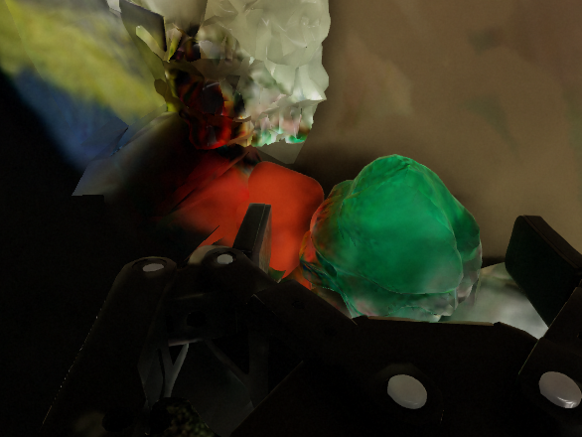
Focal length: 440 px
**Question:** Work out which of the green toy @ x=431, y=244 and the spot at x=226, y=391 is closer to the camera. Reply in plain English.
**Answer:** The green toy @ x=431, y=244 is nearer.

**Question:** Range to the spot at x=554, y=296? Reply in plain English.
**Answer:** I'd estimate 126 millimetres.

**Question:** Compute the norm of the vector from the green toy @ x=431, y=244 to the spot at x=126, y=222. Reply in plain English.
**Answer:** Roughly 104 millimetres.

